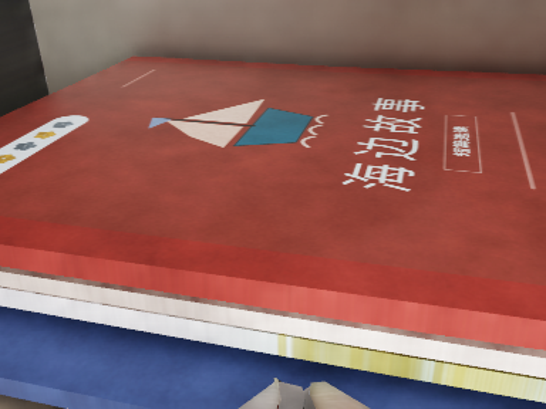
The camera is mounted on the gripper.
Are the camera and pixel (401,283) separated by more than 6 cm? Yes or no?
Yes.
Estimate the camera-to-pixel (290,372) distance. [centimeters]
Looks like 11.6 cm.
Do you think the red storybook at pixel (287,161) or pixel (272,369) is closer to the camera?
That's pixel (272,369).
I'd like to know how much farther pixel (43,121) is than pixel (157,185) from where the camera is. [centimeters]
About 4.4 cm.
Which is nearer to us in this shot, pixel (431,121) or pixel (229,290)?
Closer: pixel (229,290)
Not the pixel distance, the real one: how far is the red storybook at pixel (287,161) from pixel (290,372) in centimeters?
Close to 6.3 cm.
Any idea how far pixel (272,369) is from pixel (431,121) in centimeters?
Looks like 10.4 cm.
